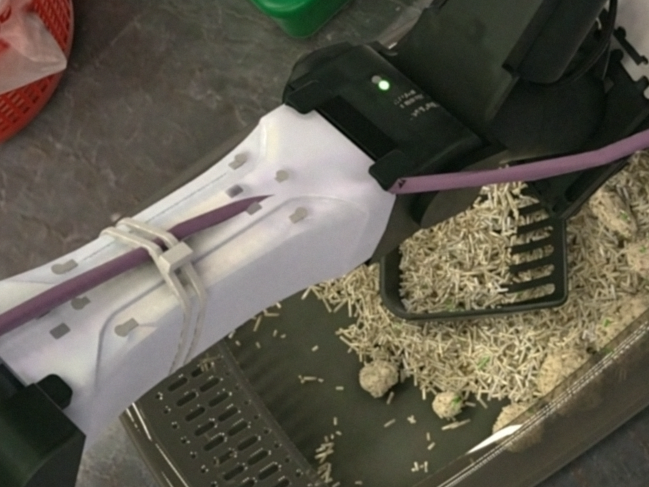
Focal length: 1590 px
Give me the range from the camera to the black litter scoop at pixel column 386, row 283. about 0.945 m
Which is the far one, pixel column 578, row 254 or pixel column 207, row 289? pixel column 578, row 254
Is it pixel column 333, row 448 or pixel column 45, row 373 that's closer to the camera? pixel column 45, row 373
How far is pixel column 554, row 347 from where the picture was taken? about 0.939 m
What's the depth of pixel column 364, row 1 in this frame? about 1.031 m
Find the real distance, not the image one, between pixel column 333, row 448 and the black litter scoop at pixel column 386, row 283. about 0.104 m
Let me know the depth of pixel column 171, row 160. about 1.022 m
